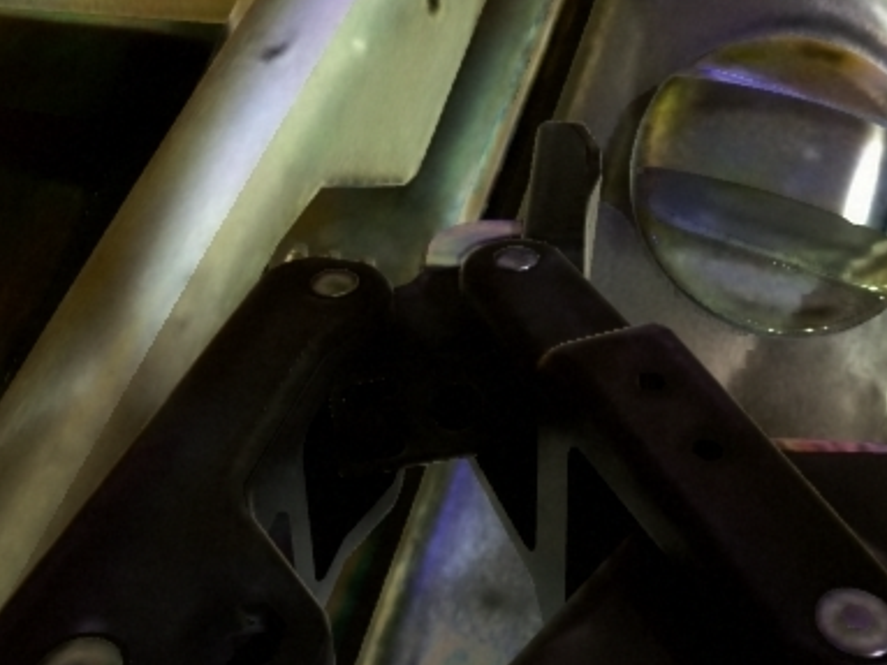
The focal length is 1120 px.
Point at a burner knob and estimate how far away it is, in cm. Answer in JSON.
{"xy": [858, 198], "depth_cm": 16.3}
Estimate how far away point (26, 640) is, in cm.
7.3
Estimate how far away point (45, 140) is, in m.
0.27
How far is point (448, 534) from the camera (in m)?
0.16
